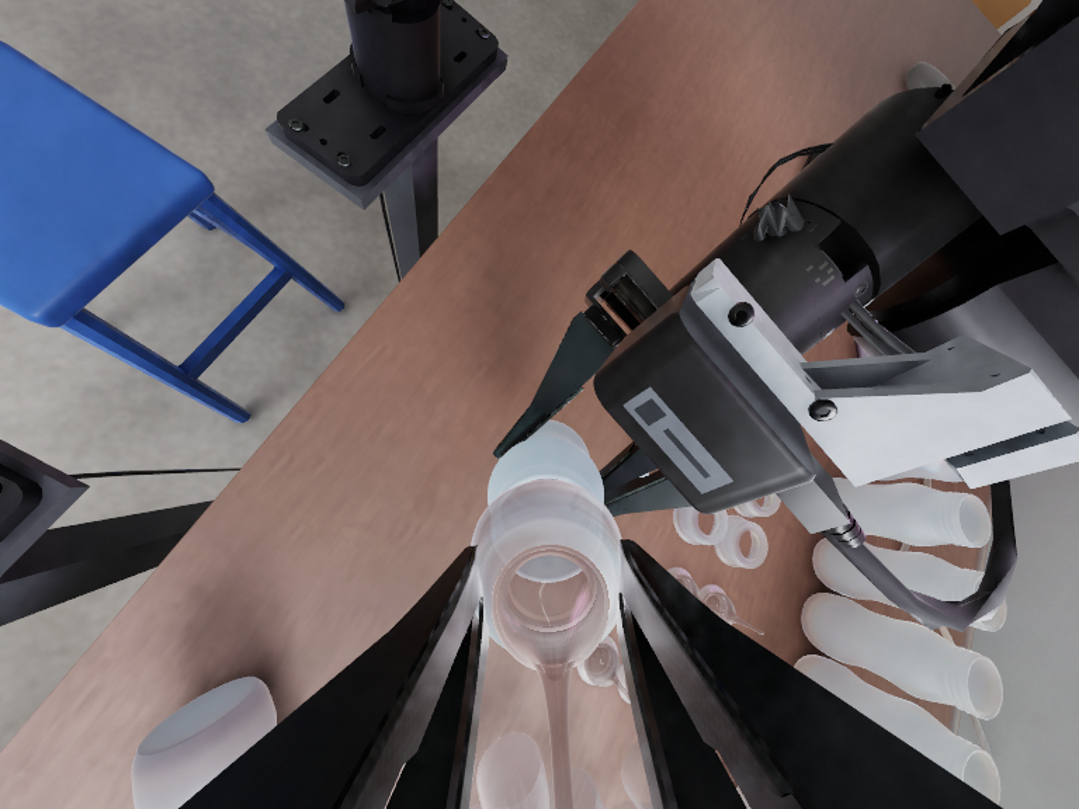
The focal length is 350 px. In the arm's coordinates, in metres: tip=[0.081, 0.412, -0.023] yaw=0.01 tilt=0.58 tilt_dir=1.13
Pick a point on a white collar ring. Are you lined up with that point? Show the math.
White collar ring: pixel (728, 552)
Going straight down, the gripper lands at: (503, 523)
Offset right in the picture ~ 0.210 m
Offset up in the picture ~ -0.059 m
Picture right, in the arm's axes = (cos(yaw), sin(yaw)) = (cos(0.01), sin(0.01)) = (1.000, 0.010)
Picture up, in the arm's axes = (-sin(yaw), cos(yaw)) = (-0.010, 1.000)
Move = offset right * picture right + offset up * picture up = 0.210 * (1.000, 0.010) + (-0.059) * (-0.010, 1.000) = (0.211, -0.057) m
Target = tip + move = (0.081, 0.412) + (0.211, -0.057) = (0.292, 0.355) m
Length of the move = sqrt(0.211**2 + (-0.057)**2) = 0.219 m
Lined up (within 0.02 m)? 0.219 >= 0.02, so no
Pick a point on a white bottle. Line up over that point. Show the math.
White bottle: pixel (953, 684)
Going straight down, the gripper lands at: (503, 523)
Offset right in the picture ~ 0.299 m
Offset up in the picture ~ -0.132 m
Picture right, in the arm's axes = (cos(yaw), sin(yaw)) = (cos(0.01), sin(0.01)) = (1.000, 0.010)
Picture up, in the arm's axes = (-sin(yaw), cos(yaw)) = (-0.010, 1.000)
Move = offset right * picture right + offset up * picture up = 0.299 * (1.000, 0.010) + (-0.132) * (-0.010, 1.000) = (0.300, -0.129) m
Target = tip + move = (0.081, 0.412) + (0.300, -0.129) = (0.381, 0.283) m
Length of the move = sqrt(0.300**2 + (-0.129)**2) = 0.327 m
Lined up before moving (within 0.02 m)? 0.327 >= 0.02, so no
